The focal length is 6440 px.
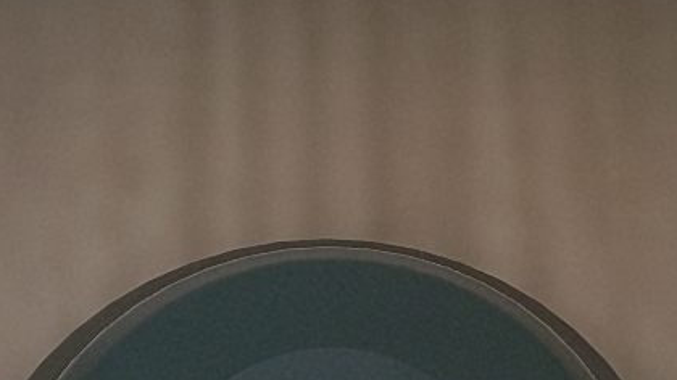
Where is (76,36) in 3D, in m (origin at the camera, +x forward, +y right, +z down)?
(0.650, -0.026, -0.016)

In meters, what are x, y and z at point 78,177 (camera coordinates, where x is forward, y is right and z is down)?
(0.641, -0.026, -0.001)

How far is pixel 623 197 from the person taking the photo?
2.109ft

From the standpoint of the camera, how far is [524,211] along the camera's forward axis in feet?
2.10

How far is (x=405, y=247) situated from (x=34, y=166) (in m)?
0.05

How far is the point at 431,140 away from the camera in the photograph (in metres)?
0.65

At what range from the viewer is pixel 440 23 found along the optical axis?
2.142ft

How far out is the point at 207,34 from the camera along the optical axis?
0.65 meters

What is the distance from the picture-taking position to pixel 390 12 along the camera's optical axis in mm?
653

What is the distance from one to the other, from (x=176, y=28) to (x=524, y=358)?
0.236 ft

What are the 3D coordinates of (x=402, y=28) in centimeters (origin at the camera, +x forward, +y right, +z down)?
(65.2, 0.6, -1.6)

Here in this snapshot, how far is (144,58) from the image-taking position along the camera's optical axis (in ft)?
2.13

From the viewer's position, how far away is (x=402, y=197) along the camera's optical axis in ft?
2.10

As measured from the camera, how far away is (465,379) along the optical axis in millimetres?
592
